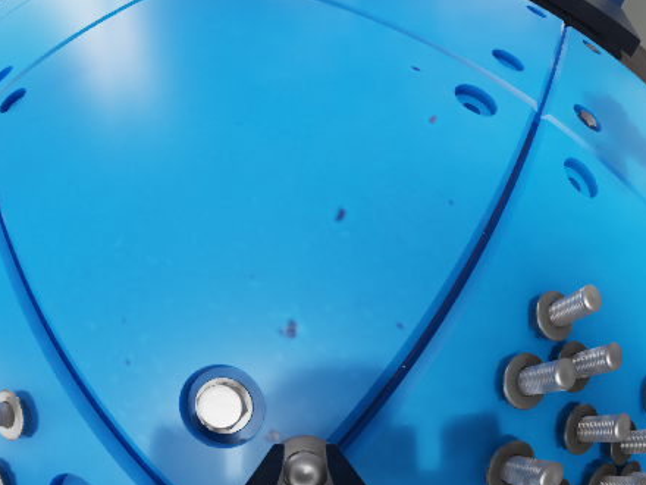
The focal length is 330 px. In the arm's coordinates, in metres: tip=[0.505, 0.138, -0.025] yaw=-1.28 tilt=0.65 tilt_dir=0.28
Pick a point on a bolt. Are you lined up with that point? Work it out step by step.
Bolt: at (228, 403)
Spot straight below the gripper: (303, 444)
Offset right in the image ≈ -0.038 m
Offset up in the image ≈ 0.018 m
Image right, in the arm's axes = (cos(yaw), sin(yaw)) = (cos(-1.28), sin(-1.28)) = (0.287, -0.958)
Image up, in the arm's axes = (-sin(yaw), cos(yaw)) = (0.958, 0.287)
Move = offset right × image right + offset up × image up = -0.038 × (0.287, -0.958) + 0.018 × (0.958, 0.287) = (0.006, 0.042) m
Target = tip + move = (0.505, 0.138) + (0.006, 0.042) = (0.511, 0.180) m
Distance to move = √(0.006² + 0.042²) = 0.042 m
Lined up (within 0.02 m)? 0.042 ≥ 0.02, so no
